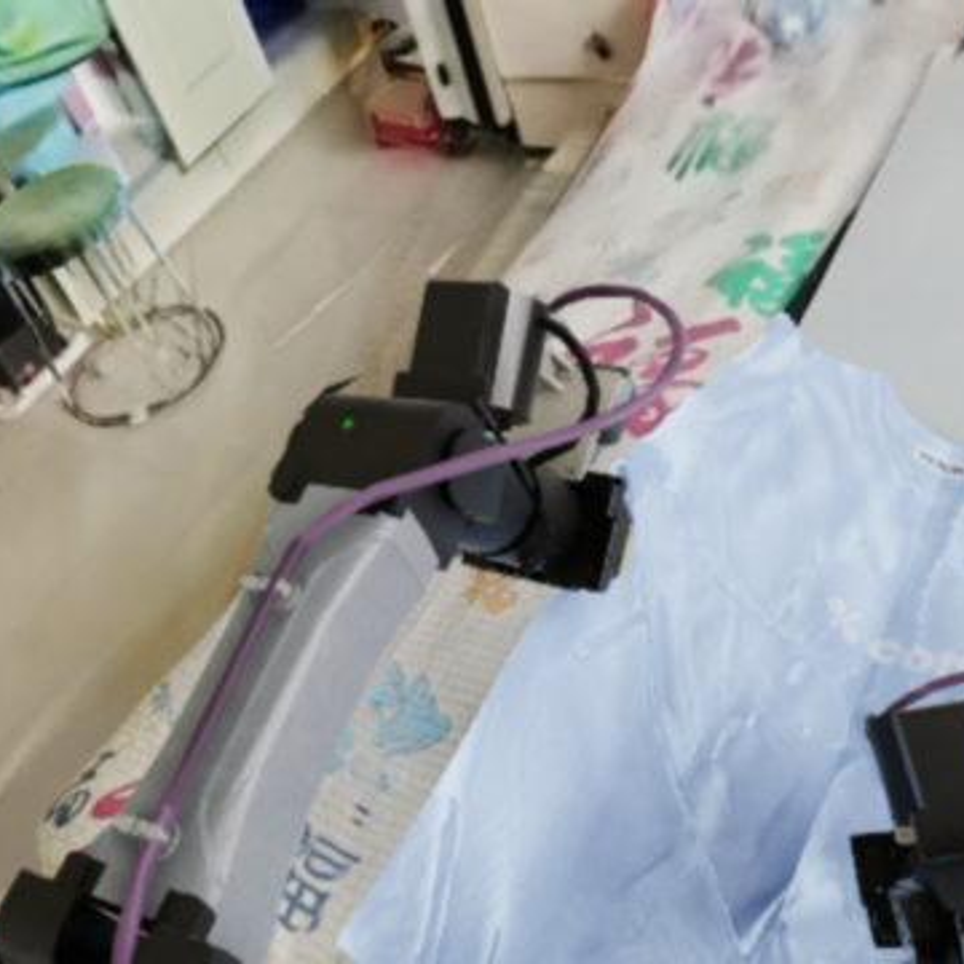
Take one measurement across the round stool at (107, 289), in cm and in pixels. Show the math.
True size ~ 29.8 cm
Edge pixels: (32, 337), (162, 256)
Size in pixels = sqrt((162 - 32)**2 + (337 - 256)**2) = 153 px
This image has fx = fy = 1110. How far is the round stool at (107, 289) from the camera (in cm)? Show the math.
Depth = focal length * true size / size in pixels = 1110 * 29.8 / 153 = 216.2 cm
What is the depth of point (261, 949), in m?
0.392
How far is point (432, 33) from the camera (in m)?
2.376
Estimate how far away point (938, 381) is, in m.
1.048
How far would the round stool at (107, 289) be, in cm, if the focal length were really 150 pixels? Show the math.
Depth = focal length * true size / size in pixels = 150 * 29.8 / 153 = 29.2 cm
